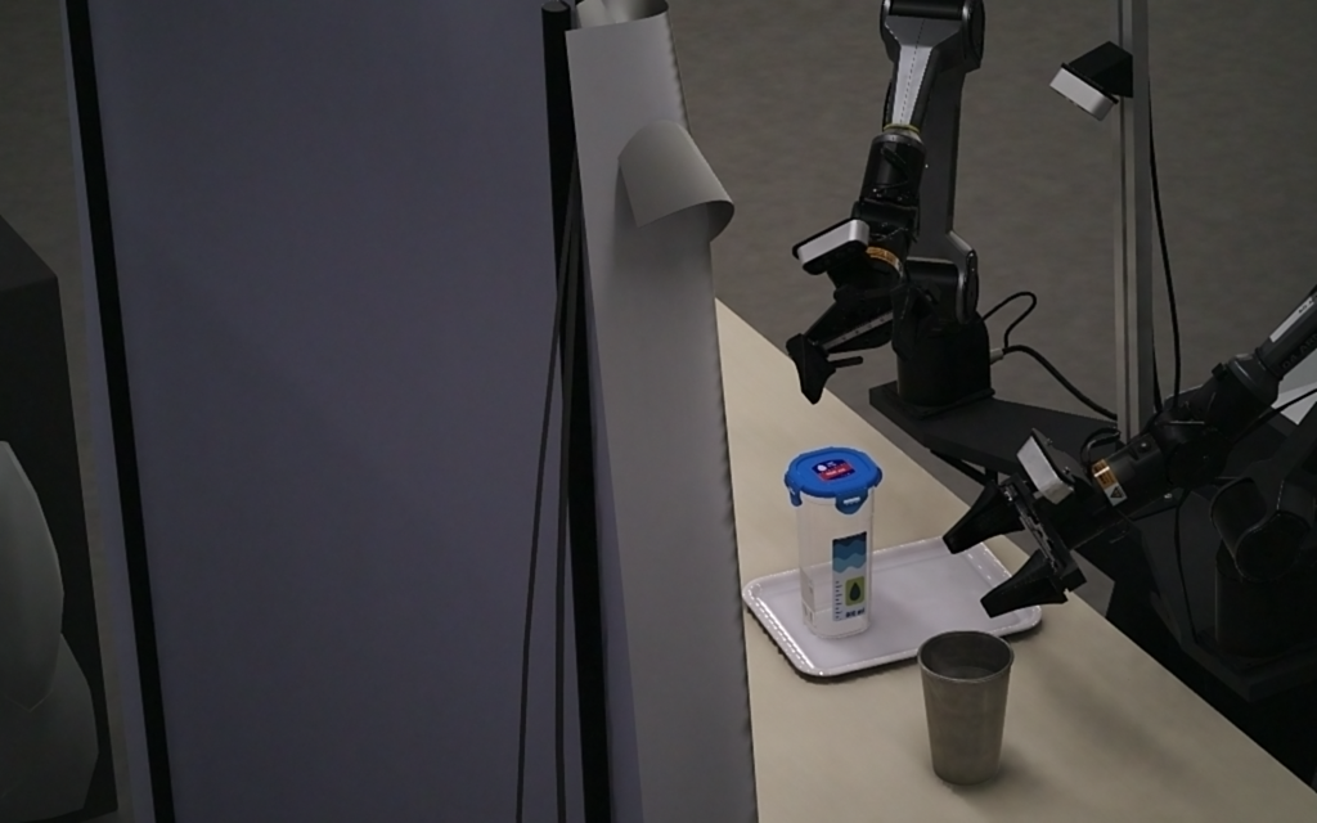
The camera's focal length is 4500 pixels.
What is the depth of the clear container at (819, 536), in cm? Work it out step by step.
Physical size ≈ 7.1 cm
Opposite edges: (799, 561), (871, 561)
Size in the image = 871 − 799 = 72 px
Depth = focal length × physical size / size in the image = 4500 × 7.1 / 72 = 443.8 cm
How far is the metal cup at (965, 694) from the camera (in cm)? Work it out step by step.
Physical size ≈ 14.3 cm
Opposite edges: (965, 630), (965, 785)
Size in the image = 785 − 630 = 155 px
Depth = focal length × physical size / size in the image = 4500 × 14.3 / 155 = 415.2 cm
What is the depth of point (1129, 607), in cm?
482.6
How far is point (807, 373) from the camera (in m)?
4.32
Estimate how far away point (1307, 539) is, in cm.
445.8
